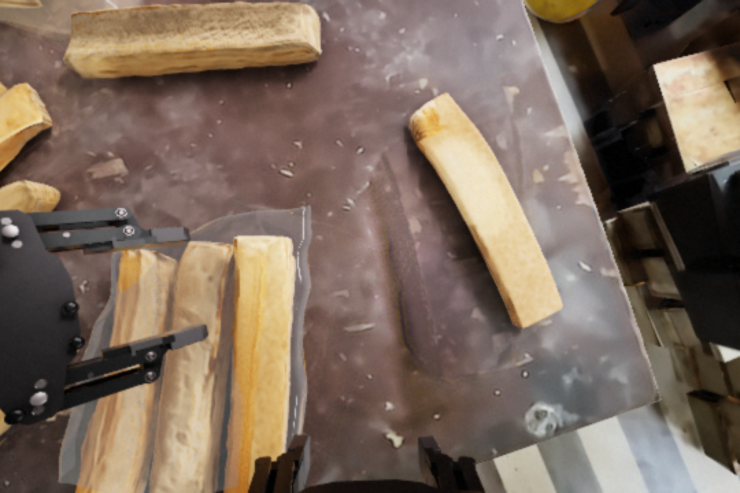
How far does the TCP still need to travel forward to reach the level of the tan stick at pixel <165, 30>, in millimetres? Looks like 18 mm.
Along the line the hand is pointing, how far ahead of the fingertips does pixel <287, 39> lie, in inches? 0.9 in along the approach axis.
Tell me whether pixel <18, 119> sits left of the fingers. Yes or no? Yes.
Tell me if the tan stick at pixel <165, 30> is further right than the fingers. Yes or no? No.
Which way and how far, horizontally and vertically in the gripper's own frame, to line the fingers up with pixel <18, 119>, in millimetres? It's 249 mm left and 210 mm up.
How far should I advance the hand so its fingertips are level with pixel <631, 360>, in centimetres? 7.2 cm along the approach axis.
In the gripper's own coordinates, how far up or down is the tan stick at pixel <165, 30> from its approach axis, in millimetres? The gripper should go 276 mm up.
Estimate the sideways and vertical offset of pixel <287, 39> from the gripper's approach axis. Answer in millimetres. You'd move 56 mm left and 272 mm up.
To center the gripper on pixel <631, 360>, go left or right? Pretty sure it's right.
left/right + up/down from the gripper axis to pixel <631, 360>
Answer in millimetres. It's 211 mm right and 34 mm up.
